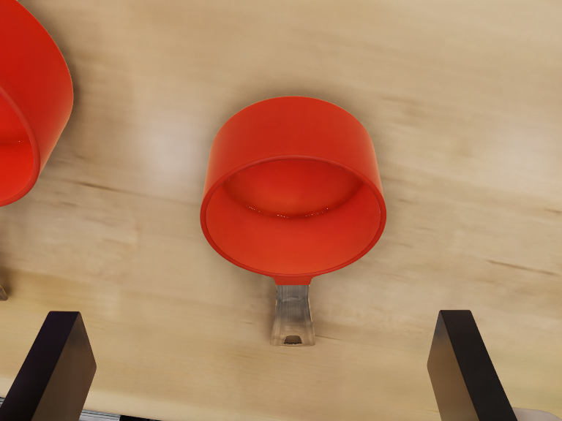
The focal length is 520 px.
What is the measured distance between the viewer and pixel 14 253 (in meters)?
0.230

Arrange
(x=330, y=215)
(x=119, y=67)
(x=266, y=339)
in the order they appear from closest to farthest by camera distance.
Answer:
(x=119, y=67), (x=330, y=215), (x=266, y=339)

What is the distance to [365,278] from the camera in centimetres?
23.5

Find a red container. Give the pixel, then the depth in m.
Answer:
(265,212), 0.213 m

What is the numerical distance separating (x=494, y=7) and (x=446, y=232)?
0.091 m

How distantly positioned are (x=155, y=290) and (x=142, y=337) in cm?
3.3

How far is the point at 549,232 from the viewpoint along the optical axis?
0.220 meters

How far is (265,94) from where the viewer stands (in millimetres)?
189

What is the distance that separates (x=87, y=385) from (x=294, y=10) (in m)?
0.130

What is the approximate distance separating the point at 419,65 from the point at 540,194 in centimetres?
7.7

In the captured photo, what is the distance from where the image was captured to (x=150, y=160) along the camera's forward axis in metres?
0.204

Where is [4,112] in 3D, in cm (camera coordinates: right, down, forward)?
(-10.0, -3.6, 18.7)

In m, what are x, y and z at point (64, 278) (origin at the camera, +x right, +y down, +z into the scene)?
(-0.099, 0.031, 0.237)

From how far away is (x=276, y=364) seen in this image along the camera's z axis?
0.267 meters

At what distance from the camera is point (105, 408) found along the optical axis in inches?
11.35

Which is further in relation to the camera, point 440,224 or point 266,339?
point 266,339

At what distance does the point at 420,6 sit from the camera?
6.75 inches

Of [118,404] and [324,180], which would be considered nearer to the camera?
[324,180]
